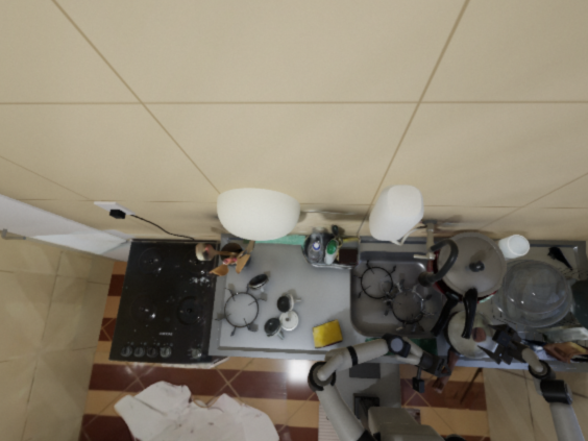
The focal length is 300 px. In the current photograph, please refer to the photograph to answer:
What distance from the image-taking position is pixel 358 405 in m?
1.775

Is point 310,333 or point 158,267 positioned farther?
point 158,267

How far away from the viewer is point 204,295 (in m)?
1.487

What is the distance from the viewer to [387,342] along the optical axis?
1.002 metres

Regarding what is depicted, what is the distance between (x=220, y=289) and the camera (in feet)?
4.376

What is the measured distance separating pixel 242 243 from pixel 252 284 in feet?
0.709

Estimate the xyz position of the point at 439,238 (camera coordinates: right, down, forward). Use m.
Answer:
(0.656, 0.085, 1.303)

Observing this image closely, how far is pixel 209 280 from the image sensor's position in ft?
4.945

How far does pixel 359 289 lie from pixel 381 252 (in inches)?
8.09

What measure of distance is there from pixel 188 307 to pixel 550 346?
1.558 m

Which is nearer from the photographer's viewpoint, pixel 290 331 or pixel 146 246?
pixel 290 331

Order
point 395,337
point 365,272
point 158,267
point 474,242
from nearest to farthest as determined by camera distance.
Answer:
point 395,337
point 474,242
point 365,272
point 158,267

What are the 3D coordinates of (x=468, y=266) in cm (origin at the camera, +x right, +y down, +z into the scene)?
(64.7, 17.4, 106.3)

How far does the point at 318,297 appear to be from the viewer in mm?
1290

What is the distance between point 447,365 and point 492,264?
1.362ft

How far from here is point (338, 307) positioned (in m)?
1.270

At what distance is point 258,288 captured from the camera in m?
1.250
